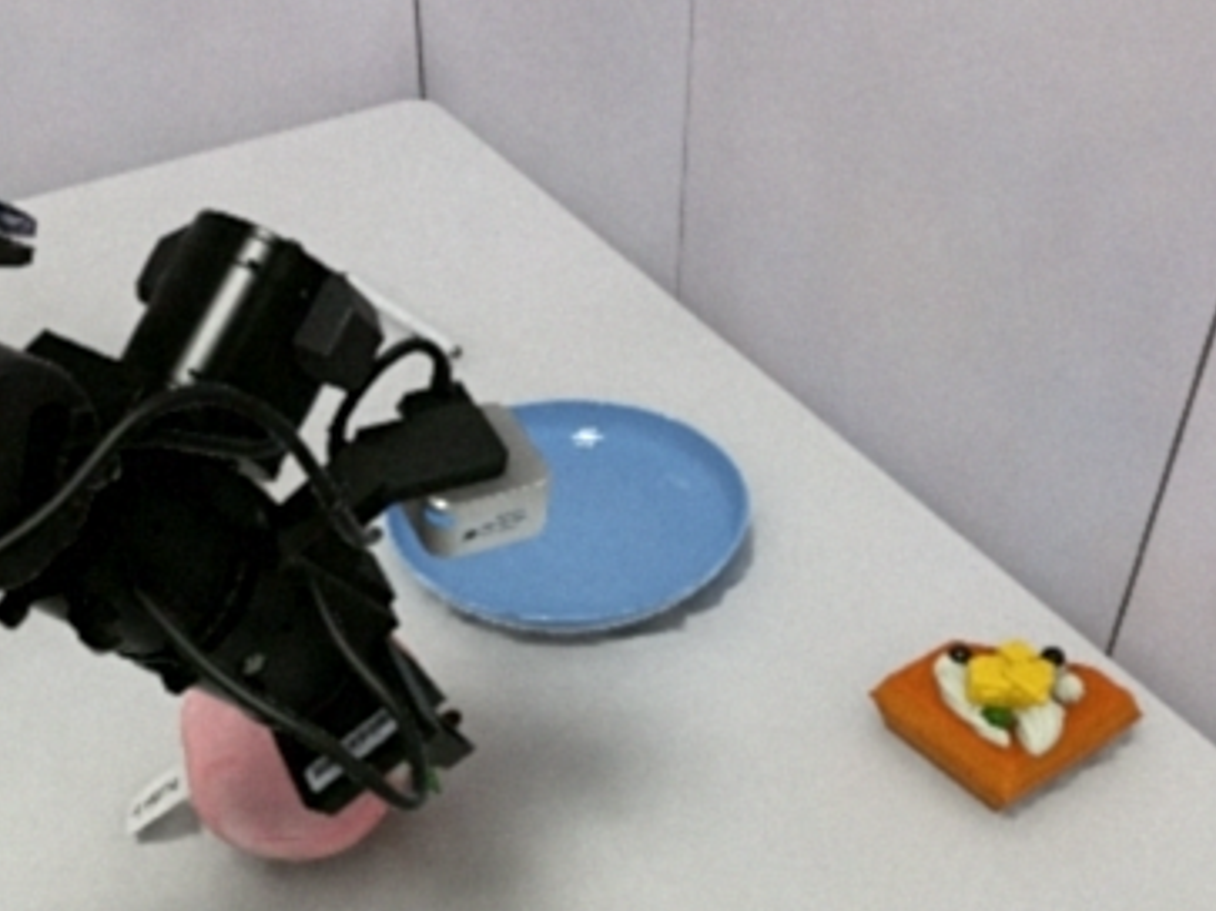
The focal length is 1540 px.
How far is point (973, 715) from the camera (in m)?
0.687
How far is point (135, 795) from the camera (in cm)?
74.7
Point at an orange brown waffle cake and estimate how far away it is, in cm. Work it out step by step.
Position in the image: (976, 705)
Endpoints: (967, 643), (1052, 779)
Size in the image = sqrt((1052 - 967)**2 + (779 - 643)**2) = 160 px
True size ~ 7.2 cm
Distance from the camera = focal length * true size / size in the image = 1540 * 7.2 / 160 = 69.3 cm
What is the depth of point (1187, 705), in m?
0.733
